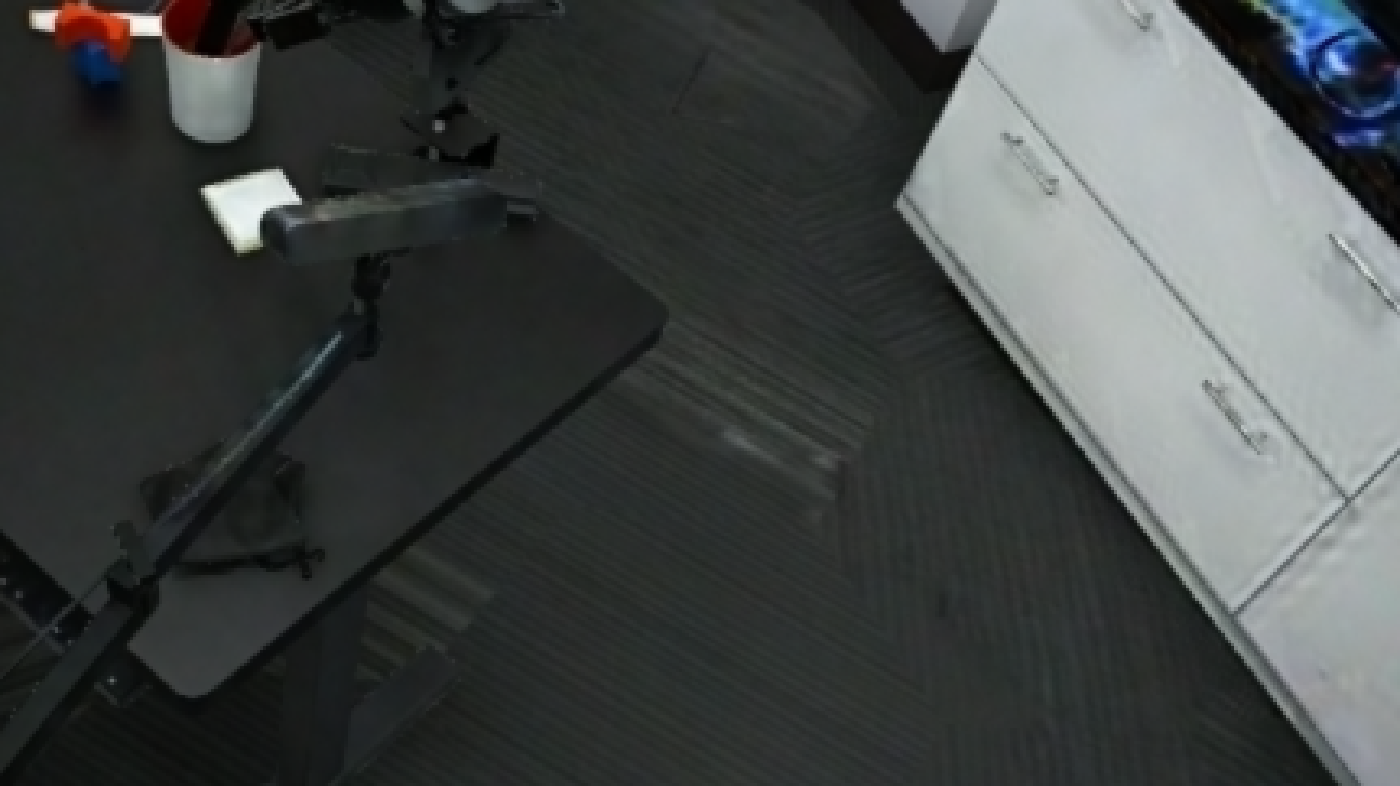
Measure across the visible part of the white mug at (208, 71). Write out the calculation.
Actual size ≈ 7.6 cm
Edge pixels: (169, 71), (255, 71)
Apparent size = 255 - 169 = 86 px
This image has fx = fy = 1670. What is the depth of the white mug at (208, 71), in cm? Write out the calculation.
Distance = focal length × actual size / apparent size = 1670 × 7.6 / 86 = 147.6 cm
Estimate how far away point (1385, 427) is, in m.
2.19
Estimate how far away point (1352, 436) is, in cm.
224.5
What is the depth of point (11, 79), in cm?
156.5
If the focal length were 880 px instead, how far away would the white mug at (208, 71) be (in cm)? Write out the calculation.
Distance = focal length × actual size / apparent size = 880 × 7.6 / 86 = 77.8 cm
